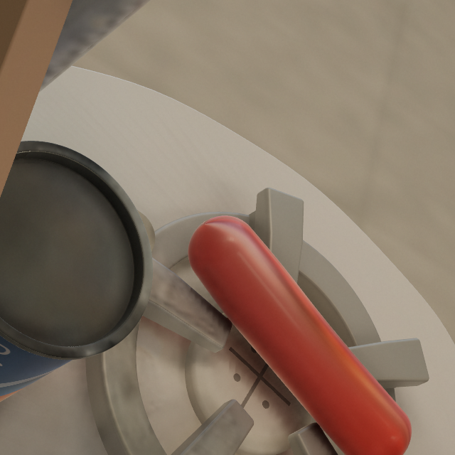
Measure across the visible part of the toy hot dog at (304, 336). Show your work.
Physical size ≈ 2.5 cm
Endpoints: (269, 366), (325, 319)
Apparent size = √((325 − 269)² + (366 − 319)²) = 73 px
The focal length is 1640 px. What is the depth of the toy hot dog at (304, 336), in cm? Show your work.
Distance = focal length × physical size ÷ apparent size = 1640 × 2.5 ÷ 73 = 56.2 cm
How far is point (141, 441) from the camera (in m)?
0.550
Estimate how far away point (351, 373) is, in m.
0.569
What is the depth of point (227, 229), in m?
0.556
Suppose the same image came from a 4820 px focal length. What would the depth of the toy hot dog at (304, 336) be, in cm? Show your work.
Distance = focal length × physical size ÷ apparent size = 4820 × 2.5 ÷ 73 = 165.1 cm
